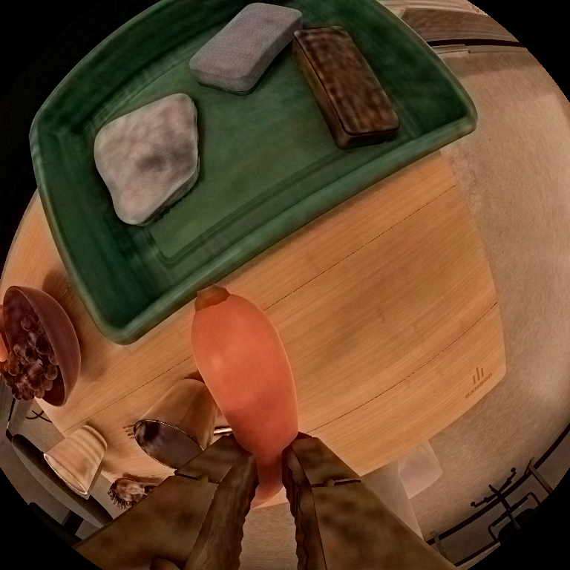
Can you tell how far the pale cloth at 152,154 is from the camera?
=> Seen from the camera, the pale cloth lies at a depth of 14.7 cm.
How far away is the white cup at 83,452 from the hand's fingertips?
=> The white cup at 83,452 is located 36.7 cm from the end effector's fingertips.
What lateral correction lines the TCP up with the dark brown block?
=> The lateral move that lines the hand up with the dark brown block is 5.5 cm to the right.
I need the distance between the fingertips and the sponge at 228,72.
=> Measured at the fingertips, my distance to the sponge is 23.8 cm.
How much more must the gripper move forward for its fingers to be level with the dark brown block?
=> Looking down the gripper's axis, the fingertips are behind the dark brown block by 8.2 cm.
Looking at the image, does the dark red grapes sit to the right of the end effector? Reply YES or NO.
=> NO.
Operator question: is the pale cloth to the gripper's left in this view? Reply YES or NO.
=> YES.
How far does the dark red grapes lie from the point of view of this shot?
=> Relative to the camera, the dark red grapes sit at a depth of 15.6 cm.
